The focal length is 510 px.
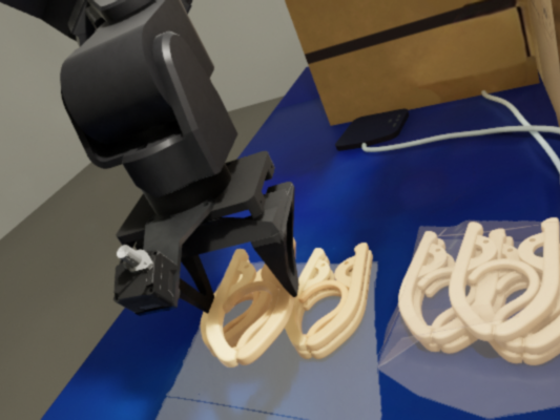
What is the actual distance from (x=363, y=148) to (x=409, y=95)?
124 millimetres

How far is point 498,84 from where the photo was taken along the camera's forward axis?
70.6 centimetres

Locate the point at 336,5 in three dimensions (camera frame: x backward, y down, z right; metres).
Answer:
(-0.724, -0.287, 0.079)

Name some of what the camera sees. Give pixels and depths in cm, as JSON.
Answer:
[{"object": "beige folding hanger", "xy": [328, 328], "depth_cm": 41.6}, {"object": "white power cable", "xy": [371, 149], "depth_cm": 69.7}]

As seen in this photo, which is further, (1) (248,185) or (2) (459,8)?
(2) (459,8)

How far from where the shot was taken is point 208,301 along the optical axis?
39.6cm

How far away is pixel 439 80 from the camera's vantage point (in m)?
0.73

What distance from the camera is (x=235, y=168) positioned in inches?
13.74

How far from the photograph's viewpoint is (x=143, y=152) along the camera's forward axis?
292mm

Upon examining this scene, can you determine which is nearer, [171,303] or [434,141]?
[171,303]

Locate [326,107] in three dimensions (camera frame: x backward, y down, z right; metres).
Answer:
(-0.825, -0.164, 0.074)

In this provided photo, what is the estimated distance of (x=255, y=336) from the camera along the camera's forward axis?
1.141 feet

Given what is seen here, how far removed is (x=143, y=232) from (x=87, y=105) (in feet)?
0.28

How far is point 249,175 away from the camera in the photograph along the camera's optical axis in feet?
1.08

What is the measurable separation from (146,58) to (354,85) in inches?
21.91

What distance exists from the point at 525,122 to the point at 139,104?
1.590 feet

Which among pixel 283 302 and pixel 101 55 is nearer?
pixel 101 55

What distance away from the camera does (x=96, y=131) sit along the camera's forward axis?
0.30m
